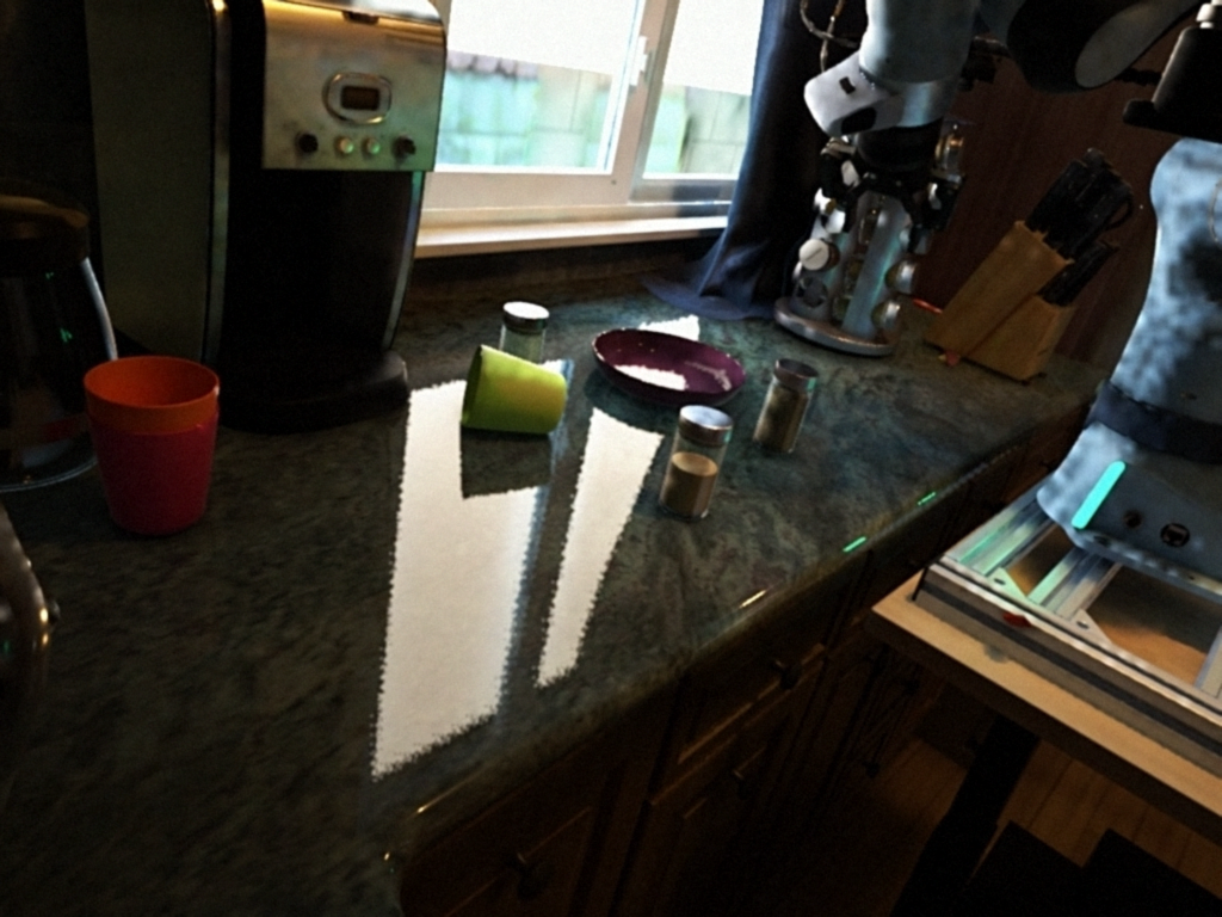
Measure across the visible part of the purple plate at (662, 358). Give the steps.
Real size ≈ 18.2 cm
Edges: (593, 352), (742, 385)
Size in the image = √((742 − 593)² + (385 − 352)²) = 153 px
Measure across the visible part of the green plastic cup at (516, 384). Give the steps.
Real size ≈ 6.7 cm
Edges: (506, 430), (523, 360)
Size in the image = √((523 − 506)² + (430 − 360)²) = 72 px
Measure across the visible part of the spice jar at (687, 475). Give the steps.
Real size ≈ 4.4 cm
Edges: (666, 470), (716, 483)
Size in the image = √((716 − 666)² + (483 − 470)²) = 52 px
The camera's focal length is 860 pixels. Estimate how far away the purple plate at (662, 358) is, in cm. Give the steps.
Distance from the camera = focal length × real size / size in the image = 860 × 18.2 / 153 = 102.3 cm
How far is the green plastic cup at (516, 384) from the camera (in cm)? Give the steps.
Distance from the camera = focal length × real size / size in the image = 860 × 6.7 / 72 = 80.0 cm
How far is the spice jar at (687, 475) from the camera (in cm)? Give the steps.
Distance from the camera = focal length × real size / size in the image = 860 × 4.4 / 52 = 72.8 cm
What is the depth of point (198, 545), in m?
0.584
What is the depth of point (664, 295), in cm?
133.5
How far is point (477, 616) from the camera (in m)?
0.577
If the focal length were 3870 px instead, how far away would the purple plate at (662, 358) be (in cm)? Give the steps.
Distance from the camera = focal length × real size / size in the image = 3870 × 18.2 / 153 = 460.4 cm
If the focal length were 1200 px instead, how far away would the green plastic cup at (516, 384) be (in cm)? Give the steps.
Distance from the camera = focal length × real size / size in the image = 1200 × 6.7 / 72 = 111.7 cm
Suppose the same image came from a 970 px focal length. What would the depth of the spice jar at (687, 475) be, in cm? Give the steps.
Distance from the camera = focal length × real size / size in the image = 970 × 4.4 / 52 = 82.1 cm
